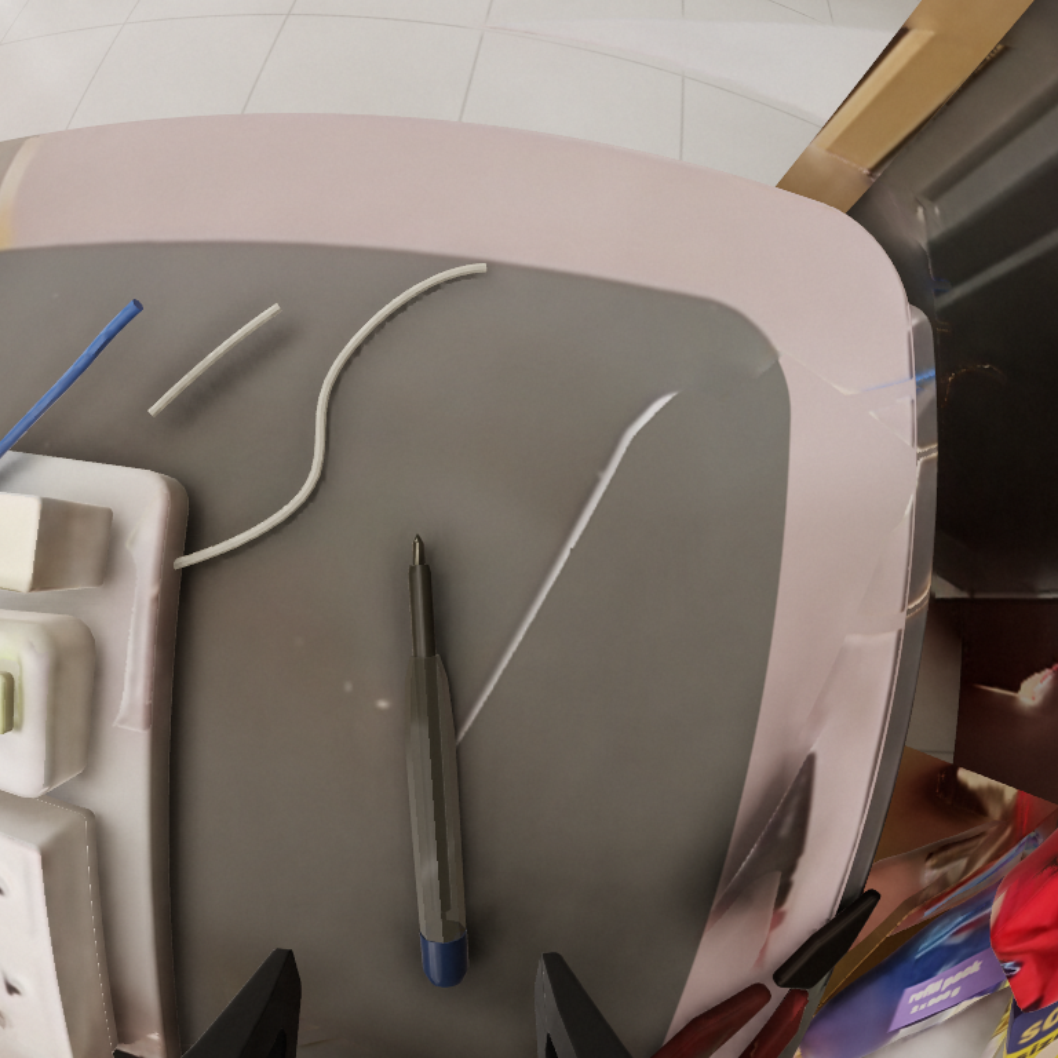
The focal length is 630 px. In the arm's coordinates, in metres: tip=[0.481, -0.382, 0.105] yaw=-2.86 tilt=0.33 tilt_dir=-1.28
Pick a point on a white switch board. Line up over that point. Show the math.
White switch board: at (77, 854)
Going straight down, the gripper lands at: (422, 859)
Gap right in the picture ≈ -0.088 m
Gap up in the picture ≈ -0.001 m
Picture right, in the arm's axes = (cos(yaw), sin(yaw)) = (cos(-2.86), sin(-2.86)) = (-0.961, -0.278)
Picture up, in the arm's axes = (-sin(yaw), cos(yaw)) = (0.278, -0.961)
Move = gap right * picture right + gap up * picture up = -0.088 * (-0.961, -0.278) + (-0.001) * (0.278, -0.961) = (0.084, 0.025) m
Target = tip + move = (0.481, -0.382) + (0.084, 0.025) = (0.565, -0.357) m
Distance to move = sqrt(0.084^2 + 0.025^2) = 0.088 m
Already lined up (within 0.02 m)? 0.088 >= 0.02, so no
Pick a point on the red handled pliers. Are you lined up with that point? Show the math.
Red handled pliers: at (807, 974)
Going straight down, the gripper lands at: (422, 859)
Gap right in the picture ≈ 0.122 m
Gap up in the picture ≈ -0.060 m
Picture right, in the arm's axes = (cos(yaw), sin(yaw)) = (cos(-2.86), sin(-2.86)) = (-0.961, -0.278)
Picture up, in the arm's axes = (-sin(yaw), cos(yaw)) = (0.278, -0.961)
Move = gap right * picture right + gap up * picture up = 0.122 * (-0.961, -0.278) + (-0.060) * (0.278, -0.961) = (-0.134, 0.024) m
Target = tip + move = (0.481, -0.382) + (-0.134, 0.024) = (0.347, -0.358) m
Distance to move = sqrt((-0.134)^2 + 0.024^2) = 0.136 m
Lined up (within 0.02 m)? 0.136 >= 0.02, so no
